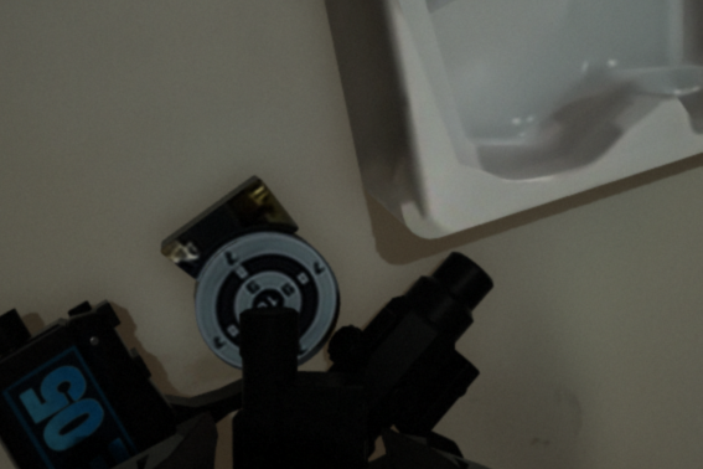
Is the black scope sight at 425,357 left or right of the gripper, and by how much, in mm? right by 37 millimetres
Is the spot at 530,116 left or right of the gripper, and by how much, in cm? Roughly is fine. right by 7 centimetres
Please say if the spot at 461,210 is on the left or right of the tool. right
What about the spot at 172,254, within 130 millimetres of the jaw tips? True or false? true
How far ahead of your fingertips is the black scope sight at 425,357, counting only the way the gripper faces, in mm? 27 millimetres
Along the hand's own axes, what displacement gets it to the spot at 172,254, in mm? left by 38 millimetres, up by 43 millimetres and forward by 19 millimetres
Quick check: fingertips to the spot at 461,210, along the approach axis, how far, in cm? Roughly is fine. 1 centimetre
